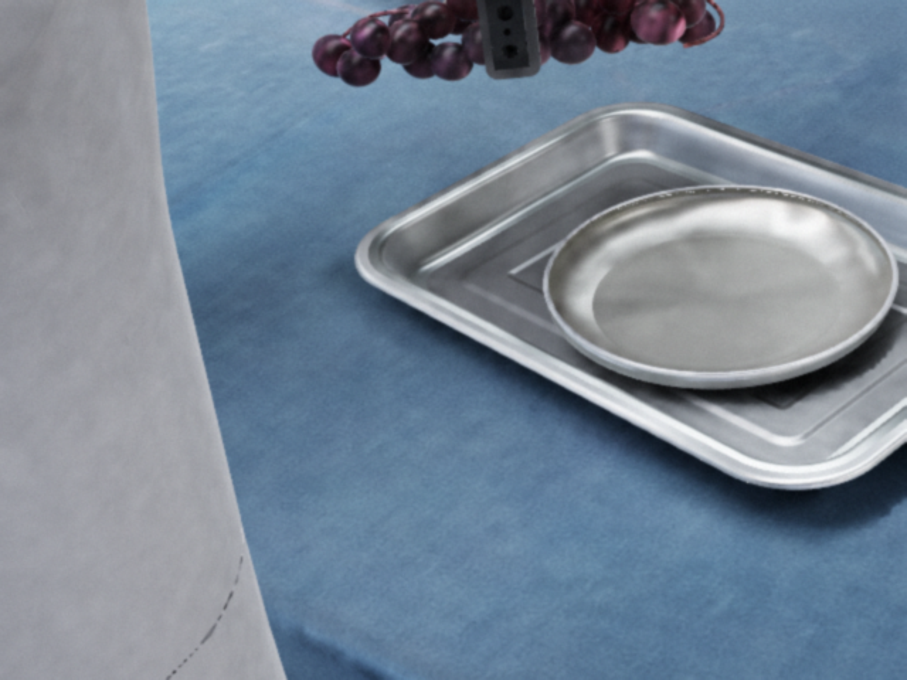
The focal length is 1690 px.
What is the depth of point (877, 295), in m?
0.655
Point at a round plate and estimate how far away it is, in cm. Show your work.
Position in the image: (731, 289)
Endpoints: (544, 297), (898, 276)
Span in the image = √((898 - 544)² + (297 - 276)²) = 355 px
Actual span ≈ 13.8 cm
Distance = focal length · actual span / span in the image = 1690 · 13.8 / 355 = 65.7 cm
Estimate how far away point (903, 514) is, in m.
0.561
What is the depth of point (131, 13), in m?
0.254
